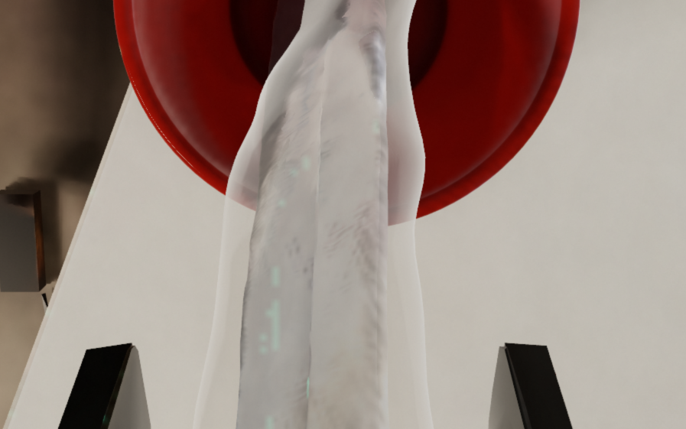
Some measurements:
> What depth does the camera see the spot at 609,90 at?
A: 0.268 metres B: 0.075 metres C: 0.142 metres D: 0.506 metres
A
> If I'm looking through this camera, how far away is the spot at 537,296?
A: 0.575 metres B: 1.166 metres C: 0.140 metres D: 0.284 metres
D
> Work out how far the spot at 617,54 is from the spot at 164,63.
A: 0.156 metres B: 0.711 metres C: 0.333 metres D: 0.073 metres
A
> depth of the spot at 617,54
A: 0.266 metres B: 0.156 metres C: 0.054 metres D: 0.092 metres
A
> Relative to the camera, is the spot at 164,63 nearer than the spot at 638,220?
A: Yes B: No
A
